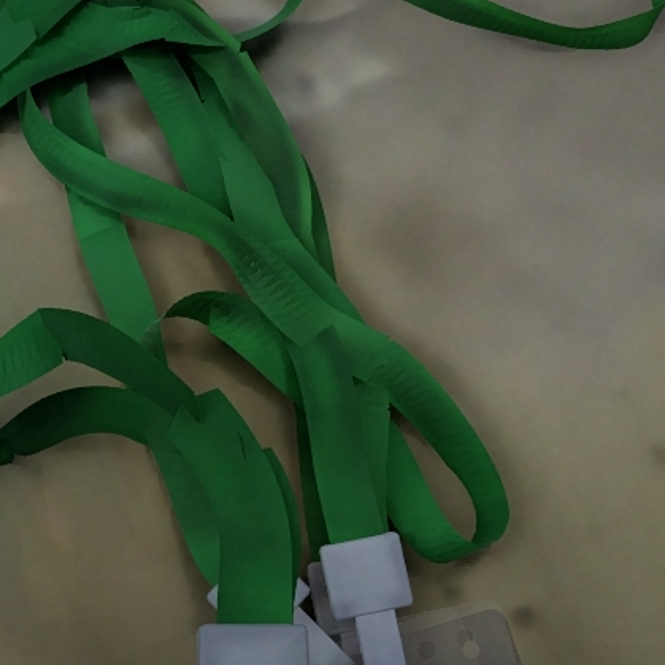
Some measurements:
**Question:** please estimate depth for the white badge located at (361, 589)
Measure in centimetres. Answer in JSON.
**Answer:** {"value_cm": 30.2}

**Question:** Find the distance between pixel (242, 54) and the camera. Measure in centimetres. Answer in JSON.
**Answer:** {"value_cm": 33.2}

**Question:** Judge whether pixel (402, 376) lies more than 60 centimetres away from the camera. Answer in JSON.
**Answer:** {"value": false}

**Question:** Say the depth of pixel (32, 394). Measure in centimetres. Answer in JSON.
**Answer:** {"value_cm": 32.4}

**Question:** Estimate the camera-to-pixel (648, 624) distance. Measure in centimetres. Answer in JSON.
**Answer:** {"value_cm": 31.8}

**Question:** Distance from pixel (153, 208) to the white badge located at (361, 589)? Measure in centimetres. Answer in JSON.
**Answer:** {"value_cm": 12.1}

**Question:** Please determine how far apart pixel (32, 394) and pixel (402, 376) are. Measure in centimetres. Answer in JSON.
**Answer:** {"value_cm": 10.5}

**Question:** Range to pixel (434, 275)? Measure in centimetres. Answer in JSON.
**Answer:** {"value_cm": 34.0}

